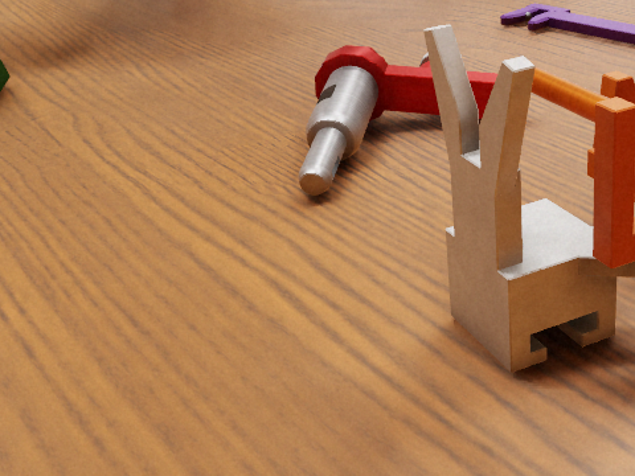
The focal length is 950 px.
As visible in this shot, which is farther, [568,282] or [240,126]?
[240,126]

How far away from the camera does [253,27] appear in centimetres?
46.4

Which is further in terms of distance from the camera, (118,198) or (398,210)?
(118,198)

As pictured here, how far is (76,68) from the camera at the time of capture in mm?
435

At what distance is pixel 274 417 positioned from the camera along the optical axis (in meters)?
0.192

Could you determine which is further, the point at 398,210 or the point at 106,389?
the point at 398,210

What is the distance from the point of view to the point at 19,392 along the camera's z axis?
0.212m

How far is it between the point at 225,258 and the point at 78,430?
7.2cm

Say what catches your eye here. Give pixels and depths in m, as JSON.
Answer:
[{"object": "red silver fitting", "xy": [357, 83], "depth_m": 0.308}]

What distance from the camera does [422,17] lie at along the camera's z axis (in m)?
0.445

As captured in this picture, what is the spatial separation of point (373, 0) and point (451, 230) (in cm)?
30.4

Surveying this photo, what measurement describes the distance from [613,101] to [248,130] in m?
0.190

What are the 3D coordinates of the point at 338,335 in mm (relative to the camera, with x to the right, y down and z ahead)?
(5, 22, 216)

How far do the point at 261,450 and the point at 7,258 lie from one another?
0.397 feet

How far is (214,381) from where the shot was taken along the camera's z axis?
206 millimetres

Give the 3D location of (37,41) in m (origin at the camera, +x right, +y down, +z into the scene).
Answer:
(-0.141, -0.099, 0.486)

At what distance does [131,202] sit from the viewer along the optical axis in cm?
29.5

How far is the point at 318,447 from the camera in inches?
7.18
